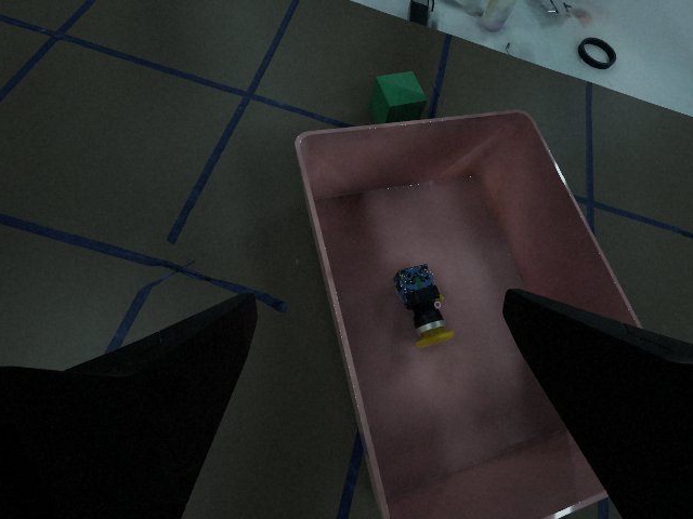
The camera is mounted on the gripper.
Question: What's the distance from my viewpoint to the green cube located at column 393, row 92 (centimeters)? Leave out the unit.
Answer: 37.9

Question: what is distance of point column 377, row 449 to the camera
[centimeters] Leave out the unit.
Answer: 29.0

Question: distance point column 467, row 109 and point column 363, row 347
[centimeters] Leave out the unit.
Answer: 36.4

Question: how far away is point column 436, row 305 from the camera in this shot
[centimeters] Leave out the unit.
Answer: 33.9

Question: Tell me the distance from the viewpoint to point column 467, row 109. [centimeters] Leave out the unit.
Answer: 45.1

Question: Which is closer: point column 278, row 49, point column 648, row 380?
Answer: point column 648, row 380

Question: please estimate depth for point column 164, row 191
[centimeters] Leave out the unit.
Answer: 35.9

